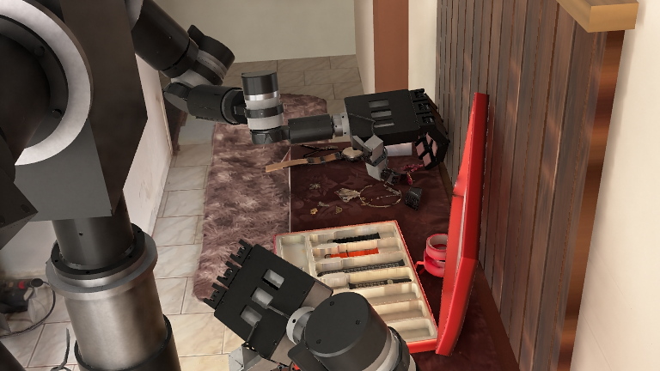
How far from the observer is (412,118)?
4.710 feet

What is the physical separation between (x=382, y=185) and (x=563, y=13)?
0.77m

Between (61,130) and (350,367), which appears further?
(61,130)

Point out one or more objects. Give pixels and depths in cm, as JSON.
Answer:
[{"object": "red roll", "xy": [436, 240], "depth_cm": 126.2}, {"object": "red box lid", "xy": [460, 249], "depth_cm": 121.0}, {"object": "red-edged compartment box", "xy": [398, 314], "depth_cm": 118.0}, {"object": "watch", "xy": [349, 156], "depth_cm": 159.6}, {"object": "black brush nozzle", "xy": [414, 196], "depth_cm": 144.3}]

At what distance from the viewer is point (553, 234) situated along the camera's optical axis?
869mm

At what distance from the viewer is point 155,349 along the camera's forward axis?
127.2 cm

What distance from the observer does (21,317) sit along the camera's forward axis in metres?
2.75

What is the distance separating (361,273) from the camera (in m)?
1.25

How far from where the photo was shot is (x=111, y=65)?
103.9 centimetres

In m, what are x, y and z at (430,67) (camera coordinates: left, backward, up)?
(-0.250, -1.853, 0.295)

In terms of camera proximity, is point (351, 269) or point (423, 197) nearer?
point (351, 269)

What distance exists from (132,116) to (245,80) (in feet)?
0.99

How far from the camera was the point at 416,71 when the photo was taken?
210.2 cm

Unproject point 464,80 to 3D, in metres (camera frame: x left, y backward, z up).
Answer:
(-0.237, -1.311, 0.186)

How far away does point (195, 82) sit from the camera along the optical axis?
1603 millimetres

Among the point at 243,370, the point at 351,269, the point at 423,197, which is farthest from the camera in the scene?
the point at 423,197

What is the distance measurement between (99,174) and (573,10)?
60.9 cm

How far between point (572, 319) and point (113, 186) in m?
0.61
